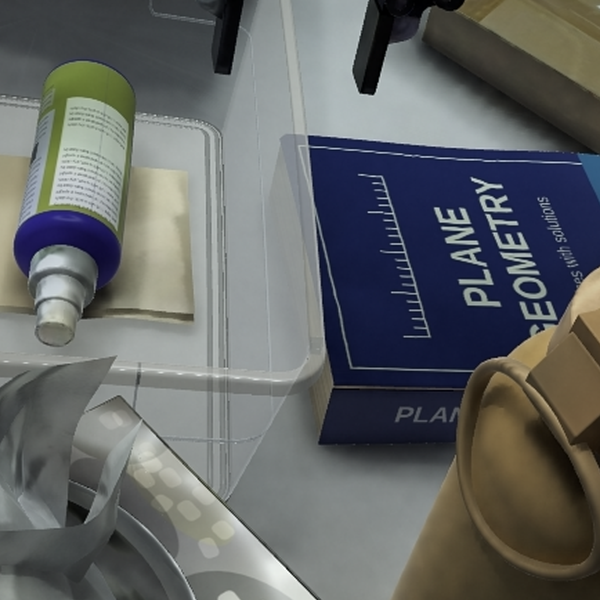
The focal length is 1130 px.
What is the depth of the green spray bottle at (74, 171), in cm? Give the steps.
Physical span ≈ 4.9 cm
Edges: (30, 164), (129, 180)
Apparent span = sqrt((129 - 30)^2 + (180 - 164)^2) = 100 px
Depth = focal length * physical span / apparent span = 1130 * 4.9 / 100 = 55.4 cm
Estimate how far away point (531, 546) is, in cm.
30.7
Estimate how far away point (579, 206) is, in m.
0.651
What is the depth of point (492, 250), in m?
0.607
